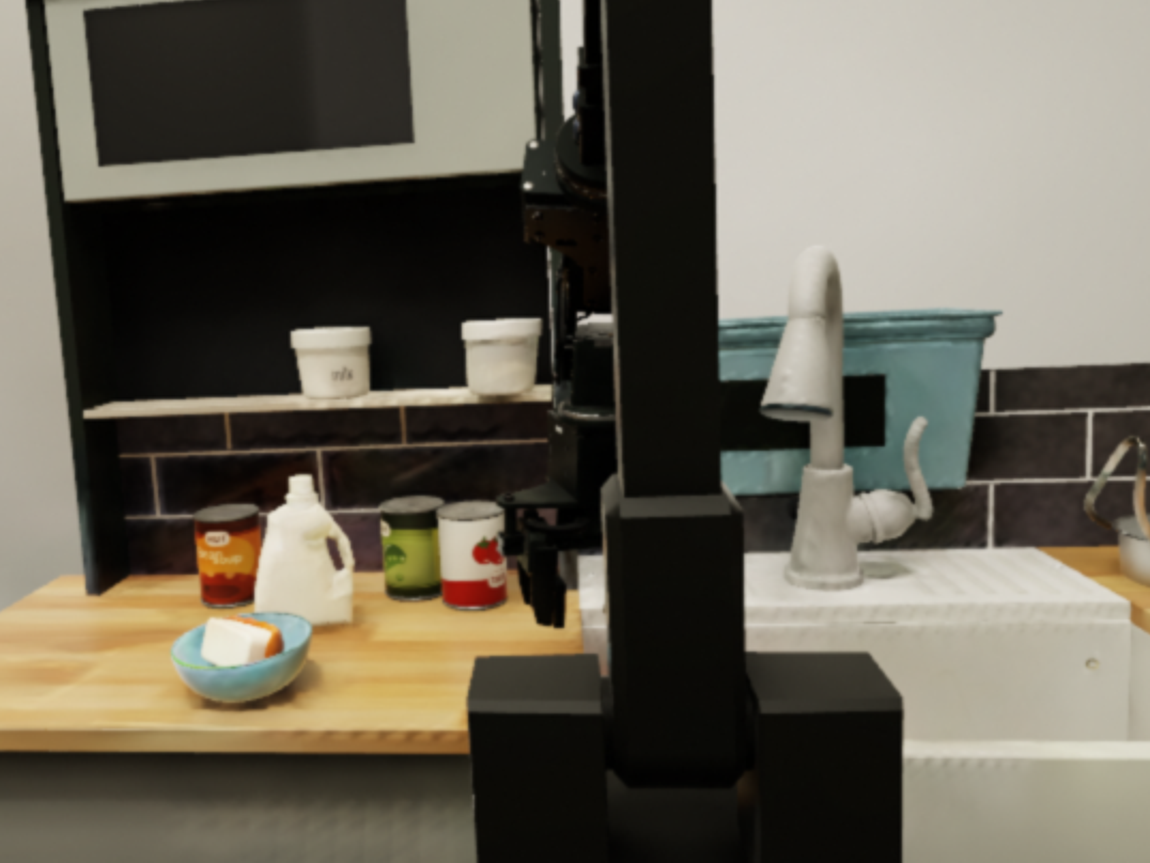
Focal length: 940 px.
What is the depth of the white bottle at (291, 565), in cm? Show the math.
Real span ≈ 5.7 cm
Edges: (258, 564), (352, 567)
Span in pixels = √((352 − 258)² + (567 − 564)²) = 94 px
Distance from the camera = focal length × real span / span in pixels = 940 × 5.7 / 94 = 57.0 cm
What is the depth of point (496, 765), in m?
0.206
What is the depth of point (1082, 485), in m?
0.649
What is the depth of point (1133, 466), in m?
0.643
